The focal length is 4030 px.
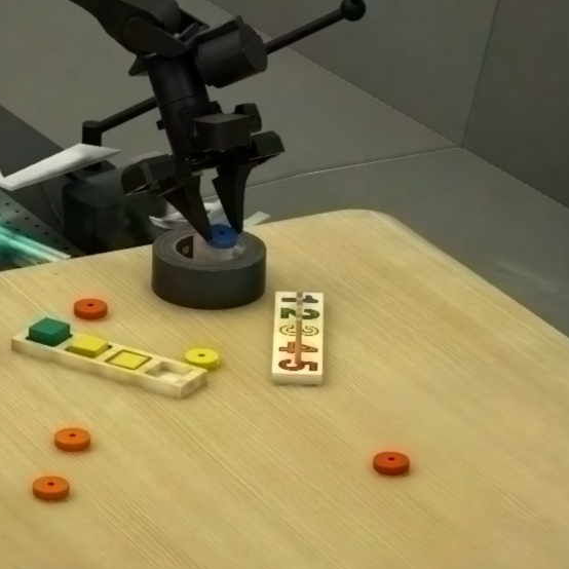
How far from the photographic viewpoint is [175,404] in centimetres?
420.0

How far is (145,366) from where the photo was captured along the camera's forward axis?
4250 mm

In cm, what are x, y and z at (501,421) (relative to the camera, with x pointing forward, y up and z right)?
(418.7, -14.2, 22.5)

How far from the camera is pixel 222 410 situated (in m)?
4.19

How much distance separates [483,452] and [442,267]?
47.6 centimetres

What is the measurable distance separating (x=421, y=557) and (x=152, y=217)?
96.8 centimetres

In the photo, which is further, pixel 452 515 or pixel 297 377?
pixel 297 377

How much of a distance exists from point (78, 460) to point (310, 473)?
23.5cm

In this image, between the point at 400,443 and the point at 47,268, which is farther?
the point at 47,268

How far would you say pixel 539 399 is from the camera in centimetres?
424.1

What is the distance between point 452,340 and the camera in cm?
437.1

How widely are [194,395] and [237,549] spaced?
351mm

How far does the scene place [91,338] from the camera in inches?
169.14

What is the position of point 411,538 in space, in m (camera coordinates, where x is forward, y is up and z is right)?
(3.936, -0.248, 0.124)

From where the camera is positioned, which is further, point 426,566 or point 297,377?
point 297,377

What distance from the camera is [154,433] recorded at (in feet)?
13.56

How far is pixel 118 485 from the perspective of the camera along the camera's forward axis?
402.2cm
